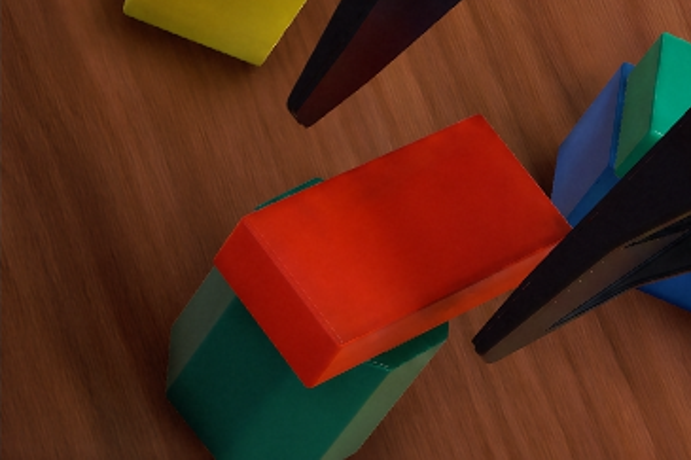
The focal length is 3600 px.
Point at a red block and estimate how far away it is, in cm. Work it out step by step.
Position in the image: (339, 294)
Edge pixels: (354, 166), (433, 327)
Size in pixels = √((433 - 354)² + (327 - 166)²) = 179 px
True size ≈ 3.1 cm
Depth = focal length · true size / size in pixels = 3600 · 3.1 / 179 = 62.3 cm
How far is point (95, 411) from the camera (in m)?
0.64
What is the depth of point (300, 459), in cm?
64.0
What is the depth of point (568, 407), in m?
0.69
